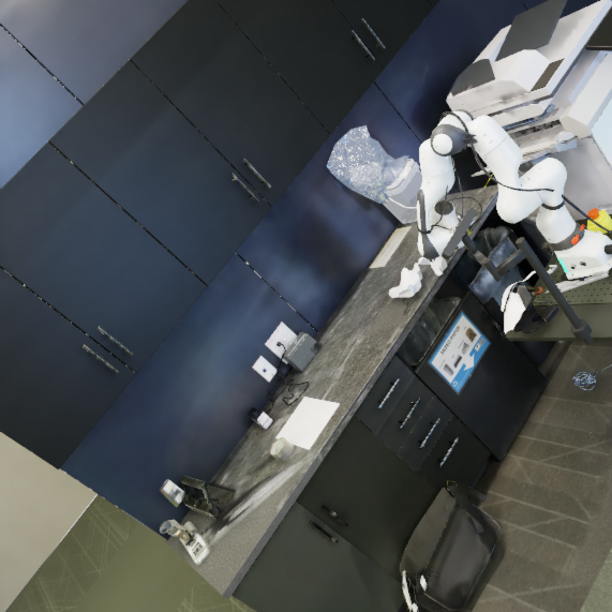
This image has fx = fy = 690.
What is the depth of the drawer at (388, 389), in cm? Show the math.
Physical size ≈ 30.2 cm
Edges: (365, 425), (405, 365)
Size in the image = √((405 - 365)² + (425 - 365)²) = 72 px
Distance from the camera = focal length × physical size / size in the image = 690 × 30.2 / 72 = 289.4 cm
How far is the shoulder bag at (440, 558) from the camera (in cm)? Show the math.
Physical size ≈ 31.8 cm
Edges: (408, 542), (478, 577)
Size in the image = √((478 - 408)² + (577 - 542)²) = 78 px
Distance from the camera = focal length × physical size / size in the image = 690 × 31.8 / 78 = 281.3 cm
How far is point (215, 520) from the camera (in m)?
2.796
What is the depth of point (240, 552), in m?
2.524
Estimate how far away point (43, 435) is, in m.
2.373
